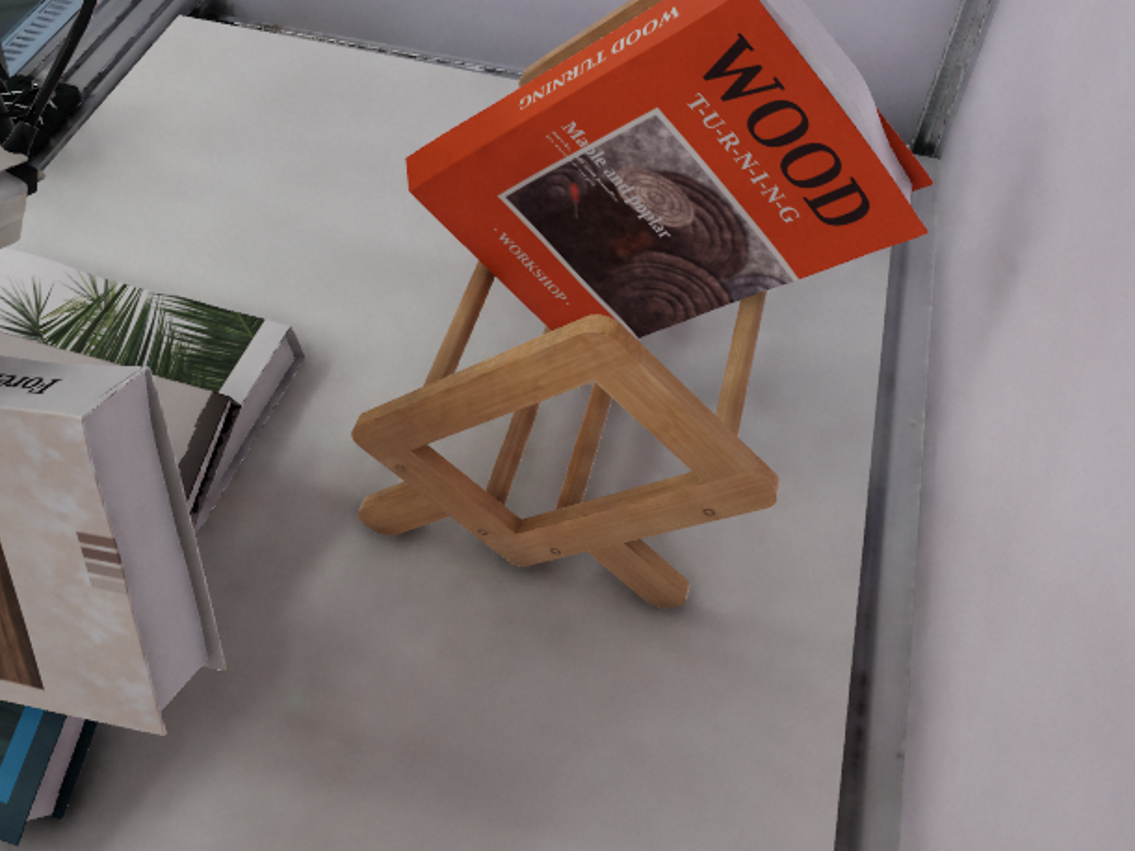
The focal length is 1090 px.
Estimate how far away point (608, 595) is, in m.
0.684
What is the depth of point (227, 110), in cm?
98.3
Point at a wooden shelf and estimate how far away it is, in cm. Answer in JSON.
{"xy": [717, 463], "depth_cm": 55.1}
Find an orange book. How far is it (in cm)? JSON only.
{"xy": [652, 149], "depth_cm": 61.8}
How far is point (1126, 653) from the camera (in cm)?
36.1
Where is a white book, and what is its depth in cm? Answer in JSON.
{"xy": [41, 599], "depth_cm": 45.9}
